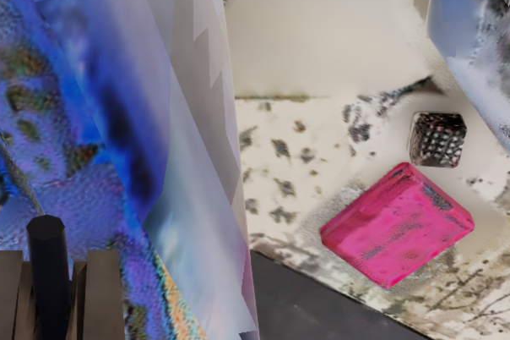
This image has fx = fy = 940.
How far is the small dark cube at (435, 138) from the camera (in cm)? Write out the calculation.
Actual span ≈ 3.8 cm
Edges: (409, 137), (464, 141)
Apparent span = sqrt((464 - 409)^2 + (141 - 137)^2) = 55 px
Distance from the camera = focal length * actual span / apparent span = 940 * 3.8 / 55 = 64.9 cm
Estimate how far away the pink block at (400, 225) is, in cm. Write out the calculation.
Actual span ≈ 9.4 cm
Edges: (351, 266), (443, 191)
Apparent span = sqrt((443 - 351)^2 + (266 - 191)^2) = 119 px
Distance from the camera = focal length * actual span / apparent span = 940 * 9.4 / 119 = 74.3 cm
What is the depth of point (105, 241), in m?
0.271
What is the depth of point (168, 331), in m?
0.298
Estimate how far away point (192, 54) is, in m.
0.364
